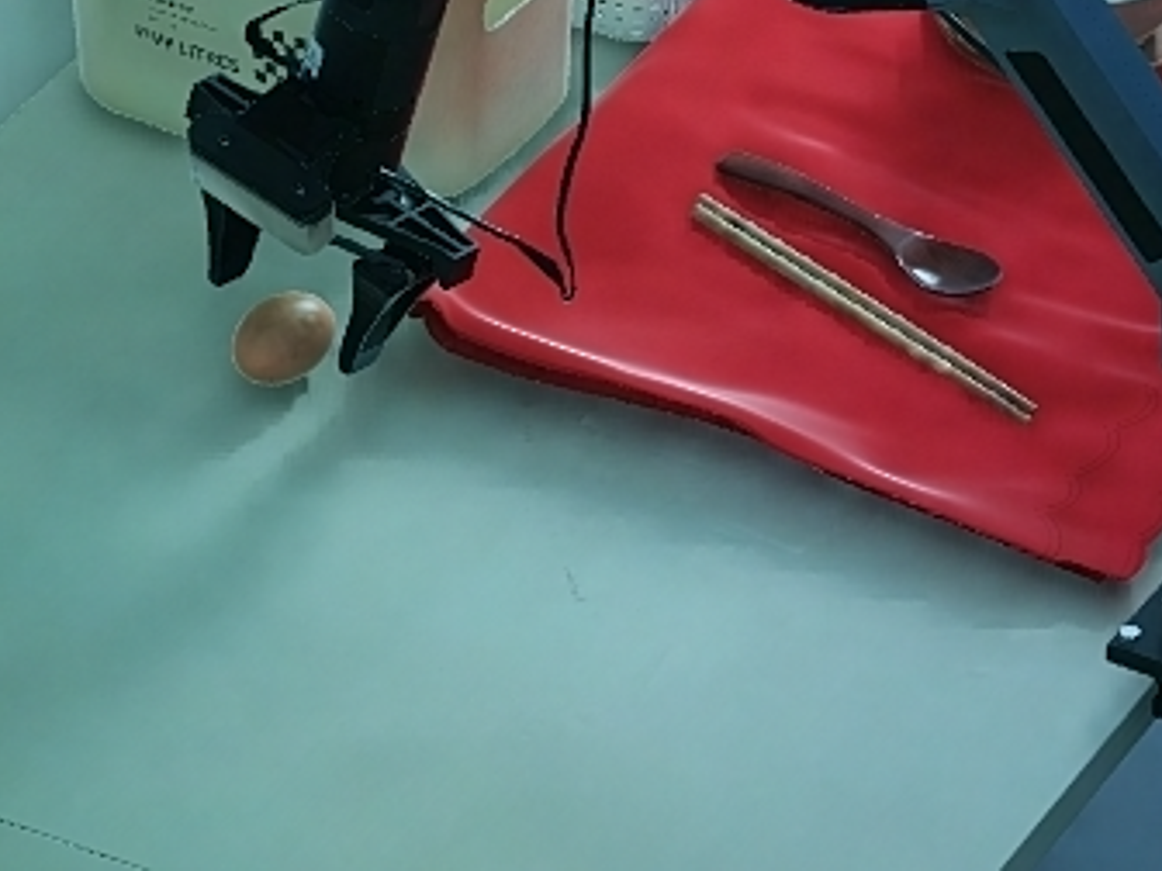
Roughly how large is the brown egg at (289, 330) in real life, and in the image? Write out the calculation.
True size ≈ 5.3 cm
Opposite edges: (244, 376), (321, 299)
Size in the image = √((321 − 244)² + (376 − 299)²) = 109 px
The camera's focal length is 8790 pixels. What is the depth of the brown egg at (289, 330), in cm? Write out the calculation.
Depth = focal length × true size ÷ size in the image = 8790 × 5.3 ÷ 109 = 427.4 cm
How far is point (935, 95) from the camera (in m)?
4.387
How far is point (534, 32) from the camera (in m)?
4.315
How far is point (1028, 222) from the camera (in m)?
4.300
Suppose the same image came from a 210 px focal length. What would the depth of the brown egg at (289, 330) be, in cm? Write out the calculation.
Depth = focal length × true size ÷ size in the image = 210 × 5.3 ÷ 109 = 10.2 cm
